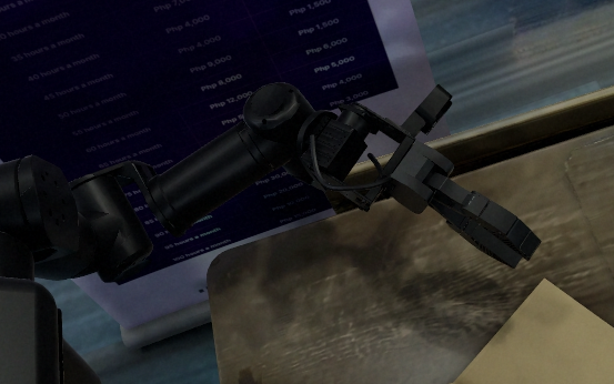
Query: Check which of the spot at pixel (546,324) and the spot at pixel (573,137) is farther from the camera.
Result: The spot at pixel (573,137), by depth.
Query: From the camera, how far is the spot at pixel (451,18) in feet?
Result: About 7.8 feet from the camera.
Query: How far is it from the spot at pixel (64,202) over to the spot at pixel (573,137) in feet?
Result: About 2.4 feet apart.
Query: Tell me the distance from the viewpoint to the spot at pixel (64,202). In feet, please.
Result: Depth: 2.9 feet.
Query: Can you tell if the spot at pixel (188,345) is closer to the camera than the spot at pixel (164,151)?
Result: no
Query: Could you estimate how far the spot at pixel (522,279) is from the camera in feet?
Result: Its depth is about 3.8 feet.
